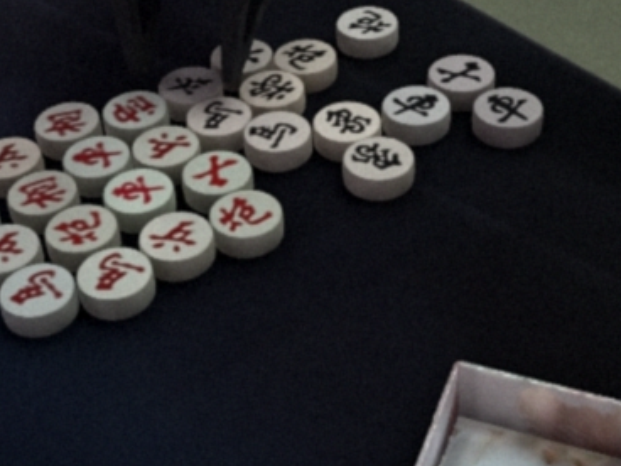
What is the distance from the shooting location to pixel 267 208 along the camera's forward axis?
431 mm

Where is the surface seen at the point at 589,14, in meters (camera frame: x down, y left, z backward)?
(-0.342, -0.436, -1.895)

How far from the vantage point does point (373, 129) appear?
1.517 ft

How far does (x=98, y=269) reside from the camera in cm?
41.1

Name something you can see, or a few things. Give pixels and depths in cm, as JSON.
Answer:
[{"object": "black soldier", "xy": [176, 95], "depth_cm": 48.6}, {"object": "red soldier", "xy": [157, 144], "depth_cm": 46.2}]

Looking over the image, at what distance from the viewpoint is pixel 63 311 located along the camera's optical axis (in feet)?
1.313

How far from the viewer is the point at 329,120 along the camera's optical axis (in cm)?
46.8

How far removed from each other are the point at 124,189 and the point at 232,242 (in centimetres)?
5.0

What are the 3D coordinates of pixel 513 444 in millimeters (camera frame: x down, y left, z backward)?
(61, -59, -356)

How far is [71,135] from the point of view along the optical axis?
1.539 feet

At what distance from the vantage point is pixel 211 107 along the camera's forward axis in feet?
1.570

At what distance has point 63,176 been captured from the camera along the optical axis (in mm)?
450

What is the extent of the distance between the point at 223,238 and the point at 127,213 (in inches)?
1.51
